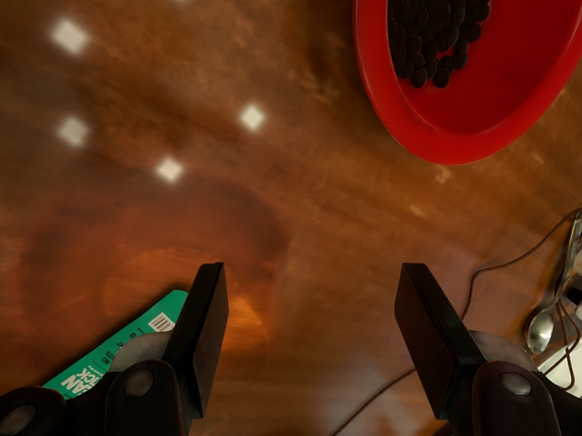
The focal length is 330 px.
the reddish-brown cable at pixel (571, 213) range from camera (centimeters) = 30.3
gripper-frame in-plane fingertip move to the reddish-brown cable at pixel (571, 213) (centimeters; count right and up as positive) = 25.2, -6.7
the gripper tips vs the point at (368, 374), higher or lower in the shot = higher
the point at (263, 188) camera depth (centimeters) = 20.4
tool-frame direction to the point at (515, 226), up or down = down
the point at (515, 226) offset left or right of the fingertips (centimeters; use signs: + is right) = 21.1
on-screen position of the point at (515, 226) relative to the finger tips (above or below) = above
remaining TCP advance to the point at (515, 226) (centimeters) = 18.9
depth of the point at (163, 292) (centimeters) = 21.0
